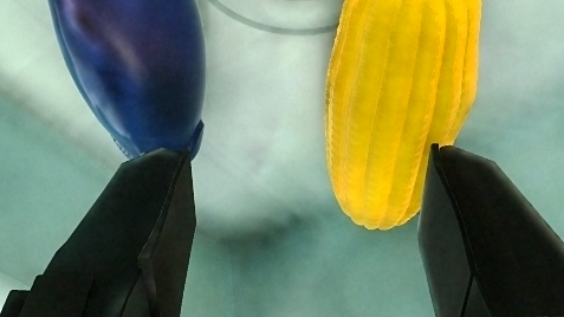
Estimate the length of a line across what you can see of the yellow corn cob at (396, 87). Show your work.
True size ≈ 3.5 cm
Opposite edges: (326, 79), (475, 97)
Size in pixels = √((475 - 326)² + (97 - 79)²) = 150 px
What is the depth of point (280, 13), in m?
0.16
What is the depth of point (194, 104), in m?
0.15
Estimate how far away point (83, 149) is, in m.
0.19
